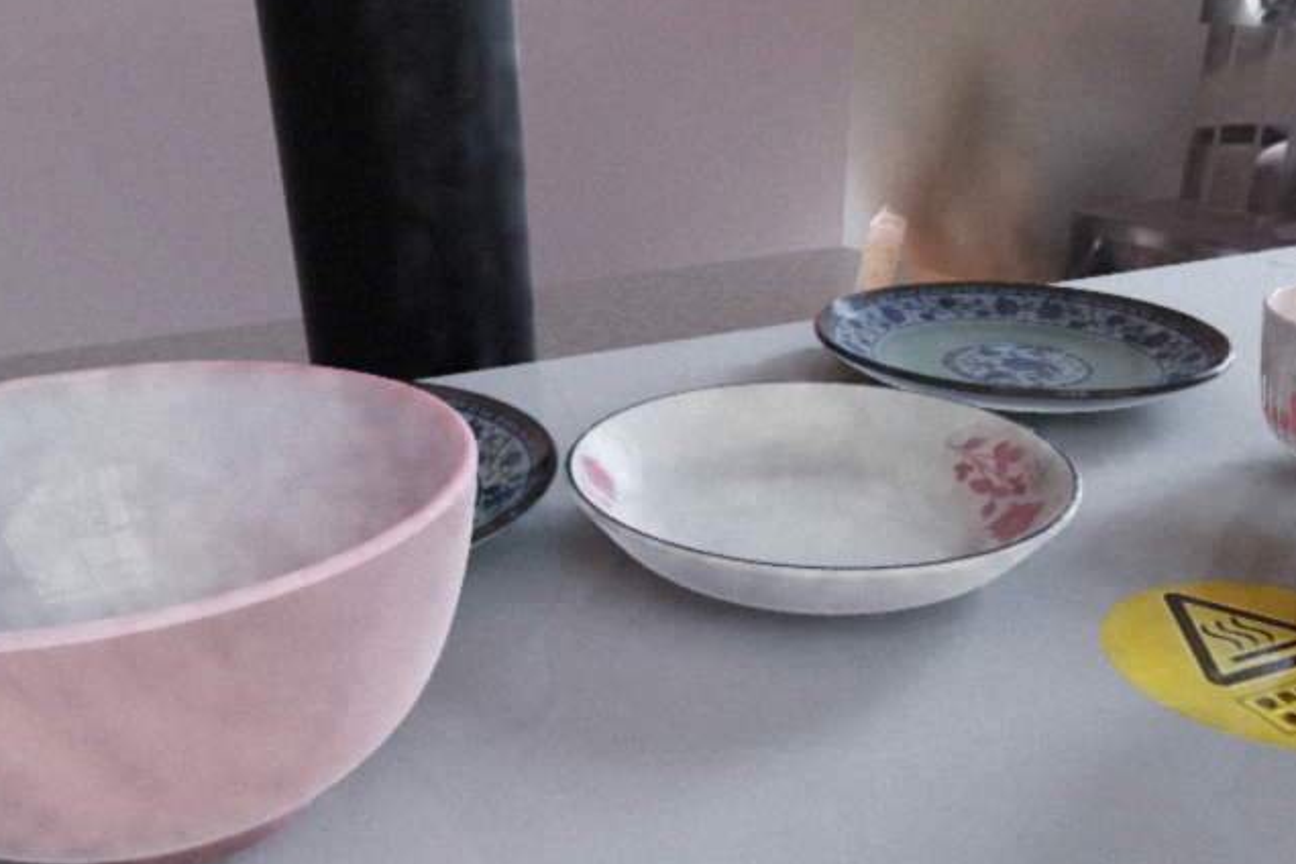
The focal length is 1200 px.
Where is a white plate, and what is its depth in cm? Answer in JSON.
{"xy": [718, 502], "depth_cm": 43.2}
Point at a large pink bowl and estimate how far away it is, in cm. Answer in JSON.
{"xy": [64, 594], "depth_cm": 30.9}
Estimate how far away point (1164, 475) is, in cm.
47.6
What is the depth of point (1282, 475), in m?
0.48
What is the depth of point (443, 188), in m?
0.73
